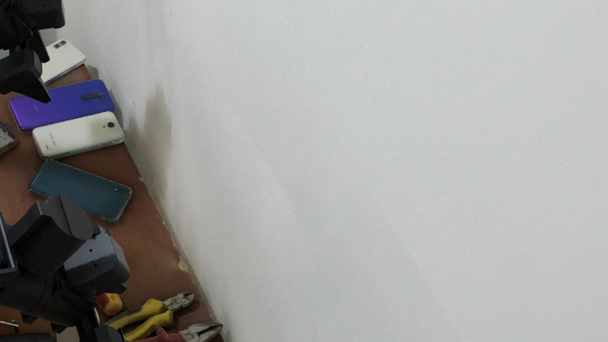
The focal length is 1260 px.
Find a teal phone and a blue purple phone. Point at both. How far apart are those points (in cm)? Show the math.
Teal phone: at (112, 196), depth: about 187.3 cm
Blue purple phone: at (65, 98), depth: about 200.9 cm
Gap in the image plane: about 16.7 cm
Depth gap = 200.9 - 187.3 = 13.6 cm
Straight-line distance = sqrt(gap in the image plane^2 + depth gap^2) = sqrt(16.7^2 + 13.6^2) = 21.5 cm
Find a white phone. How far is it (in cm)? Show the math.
Pixel: (61, 135)
Opposite edges: (35, 145), (119, 126)
Apparent span = sqrt((119 - 35)^2 + (145 - 126)^2) = 86 px
True span: about 13.6 cm
Distance = focal length * true span / apparent span = 1260 * 13.6 / 86 = 199.3 cm
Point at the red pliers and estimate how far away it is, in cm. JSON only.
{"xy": [190, 339], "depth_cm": 169.5}
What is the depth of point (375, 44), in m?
1.163
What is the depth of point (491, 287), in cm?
105.2
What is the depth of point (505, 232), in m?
1.015
